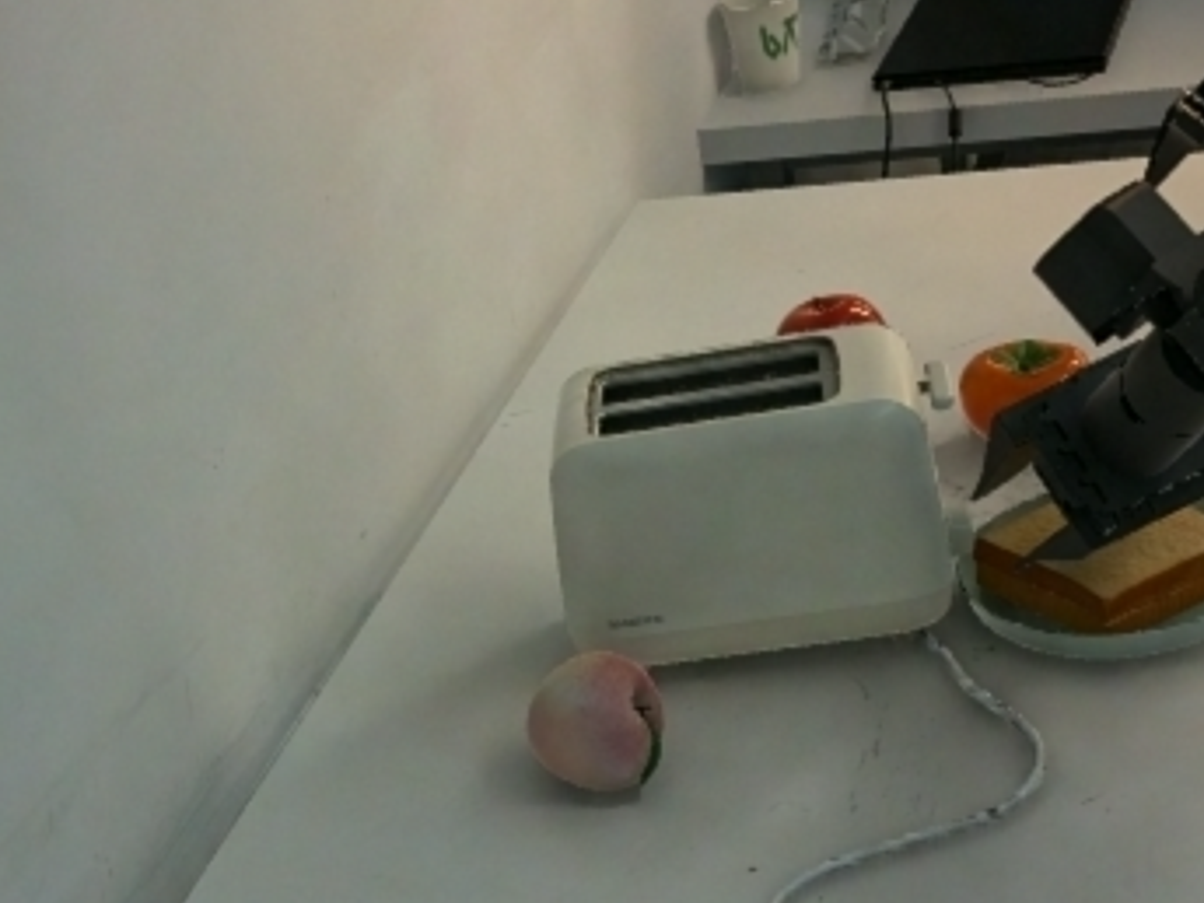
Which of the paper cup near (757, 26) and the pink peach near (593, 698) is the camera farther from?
The paper cup

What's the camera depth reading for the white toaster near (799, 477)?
~4.1 feet

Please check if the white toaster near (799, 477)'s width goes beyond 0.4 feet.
Yes

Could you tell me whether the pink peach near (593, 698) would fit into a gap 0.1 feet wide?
No

